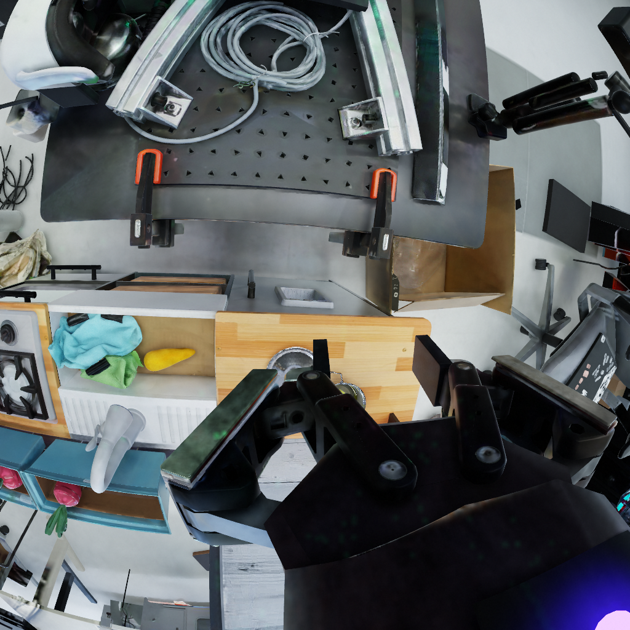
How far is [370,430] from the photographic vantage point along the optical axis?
3.18 inches

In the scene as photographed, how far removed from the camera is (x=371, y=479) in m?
0.066

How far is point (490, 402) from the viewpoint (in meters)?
0.088

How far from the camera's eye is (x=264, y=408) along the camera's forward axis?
10.5 cm

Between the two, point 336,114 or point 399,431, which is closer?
point 399,431

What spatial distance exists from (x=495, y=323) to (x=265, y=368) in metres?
1.226

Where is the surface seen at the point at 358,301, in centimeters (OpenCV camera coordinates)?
(10.6, -3.3, 77.2)

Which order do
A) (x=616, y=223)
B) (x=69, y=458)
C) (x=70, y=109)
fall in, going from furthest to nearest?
(x=616, y=223), (x=69, y=458), (x=70, y=109)

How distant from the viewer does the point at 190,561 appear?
53.51 inches

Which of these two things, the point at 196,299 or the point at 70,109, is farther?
the point at 196,299

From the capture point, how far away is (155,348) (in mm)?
578

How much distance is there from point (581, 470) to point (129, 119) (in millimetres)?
440

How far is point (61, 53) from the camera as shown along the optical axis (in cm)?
14.4

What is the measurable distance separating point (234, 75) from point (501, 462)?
39.3 centimetres

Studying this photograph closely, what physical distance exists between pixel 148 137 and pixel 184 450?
341mm

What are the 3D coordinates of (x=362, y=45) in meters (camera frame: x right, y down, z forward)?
(0.057, -0.321, 0.287)

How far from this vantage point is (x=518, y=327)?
4.549ft
